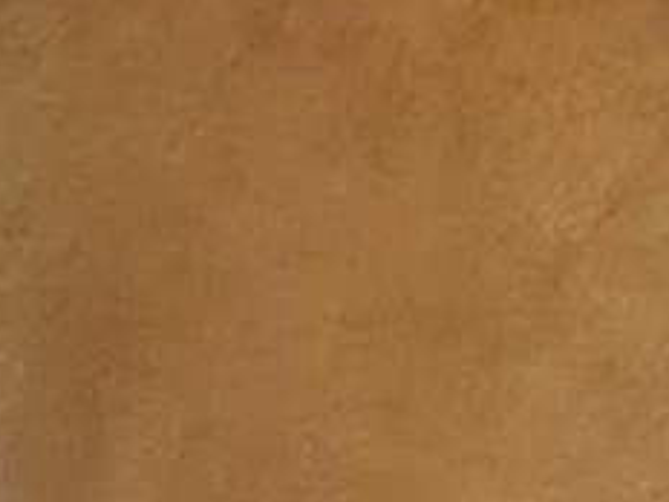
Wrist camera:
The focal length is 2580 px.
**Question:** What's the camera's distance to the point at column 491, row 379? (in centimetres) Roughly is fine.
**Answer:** It's 138 centimetres away.

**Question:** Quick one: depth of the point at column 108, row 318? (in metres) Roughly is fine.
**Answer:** Its depth is about 1.35 metres.

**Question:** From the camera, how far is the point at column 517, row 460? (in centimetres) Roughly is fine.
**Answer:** The point at column 517, row 460 sits about 140 centimetres away.

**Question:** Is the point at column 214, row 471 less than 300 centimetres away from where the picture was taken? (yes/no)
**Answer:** yes

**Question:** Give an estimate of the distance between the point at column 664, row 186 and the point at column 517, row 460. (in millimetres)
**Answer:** Around 169 millimetres, point to point.

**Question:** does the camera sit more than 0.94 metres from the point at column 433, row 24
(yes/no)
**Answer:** yes

